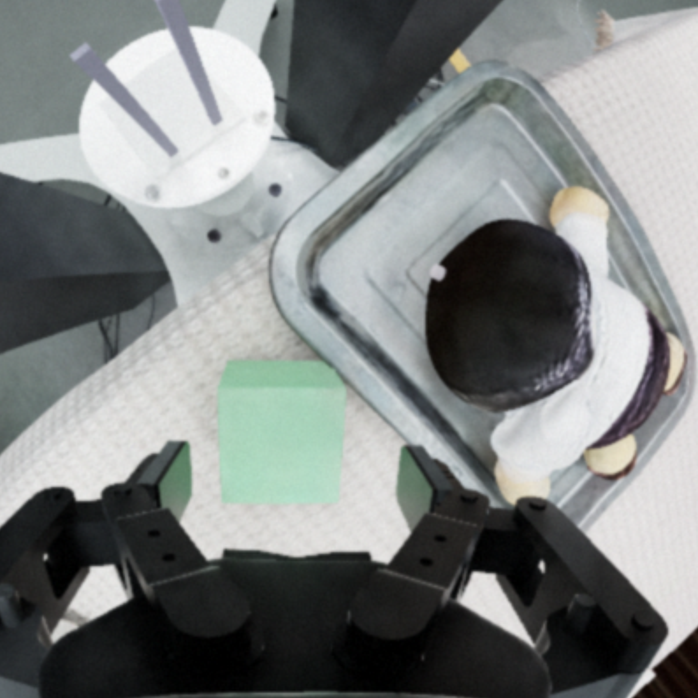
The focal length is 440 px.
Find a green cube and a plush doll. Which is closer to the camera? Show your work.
Green cube: pixel (264, 436), depth ≈ 16.9 cm
Plush doll: pixel (523, 283), depth ≈ 13.8 cm
Compare the depths: 13.8 < 16.9
Closer: plush doll
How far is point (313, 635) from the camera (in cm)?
6.3
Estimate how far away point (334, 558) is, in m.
0.09
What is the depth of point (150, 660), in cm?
5.5
